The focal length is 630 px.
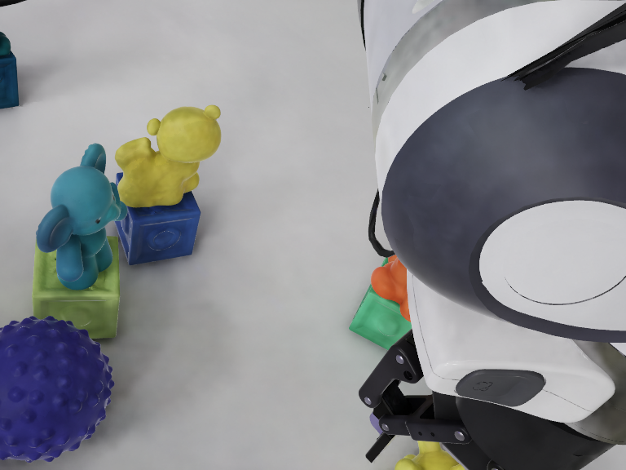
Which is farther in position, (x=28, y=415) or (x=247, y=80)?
(x=247, y=80)

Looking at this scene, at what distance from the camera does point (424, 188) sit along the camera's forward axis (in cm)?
16.1

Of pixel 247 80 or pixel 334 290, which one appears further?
pixel 247 80

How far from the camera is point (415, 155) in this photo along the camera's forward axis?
0.160 m

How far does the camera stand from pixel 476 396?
24.1 centimetres

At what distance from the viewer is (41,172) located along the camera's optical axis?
55.6 centimetres

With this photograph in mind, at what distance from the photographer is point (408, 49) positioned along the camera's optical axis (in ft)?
0.600

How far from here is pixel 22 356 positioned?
355 mm

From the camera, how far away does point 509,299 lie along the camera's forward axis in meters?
0.171

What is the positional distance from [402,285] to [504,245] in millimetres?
334

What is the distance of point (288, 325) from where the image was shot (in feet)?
1.706

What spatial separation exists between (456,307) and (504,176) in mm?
105

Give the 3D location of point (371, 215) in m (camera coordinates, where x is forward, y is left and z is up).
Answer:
(0.333, -0.031, 0.011)

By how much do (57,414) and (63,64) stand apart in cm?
42.6

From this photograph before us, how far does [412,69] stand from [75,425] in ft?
0.961

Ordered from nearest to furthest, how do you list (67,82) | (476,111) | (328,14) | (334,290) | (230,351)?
(476,111) < (230,351) < (334,290) < (67,82) < (328,14)

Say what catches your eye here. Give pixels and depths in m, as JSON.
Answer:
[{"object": "purple ball", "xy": [34, 365], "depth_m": 0.354}, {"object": "blue block", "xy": [161, 239], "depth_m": 0.510}, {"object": "light blue toy", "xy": [85, 250], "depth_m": 0.409}, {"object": "yellow toy", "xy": [147, 177], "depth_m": 0.471}]

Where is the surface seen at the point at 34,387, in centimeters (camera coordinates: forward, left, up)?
(35.0, 15.1, -8.3)
